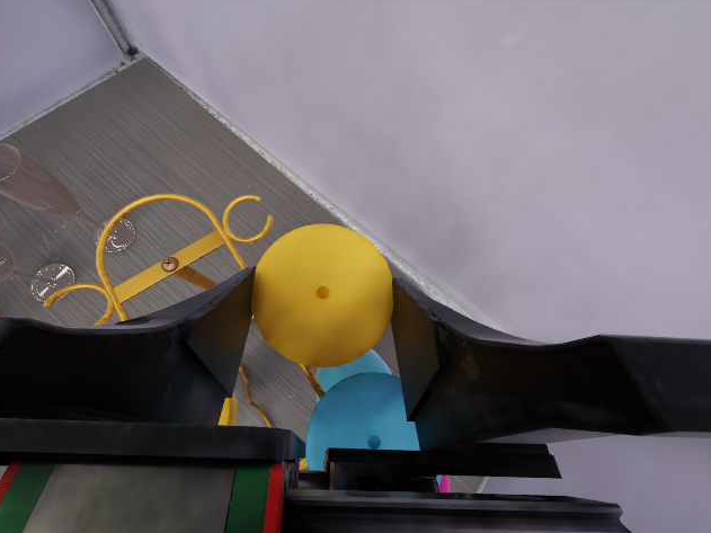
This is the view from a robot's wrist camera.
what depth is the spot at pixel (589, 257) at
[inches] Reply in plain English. Looks like 13 in.
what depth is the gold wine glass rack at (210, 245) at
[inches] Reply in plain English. Looks like 7 in.
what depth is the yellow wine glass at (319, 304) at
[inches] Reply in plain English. Looks like 6 in.
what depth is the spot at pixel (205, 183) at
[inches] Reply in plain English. Looks like 21 in.
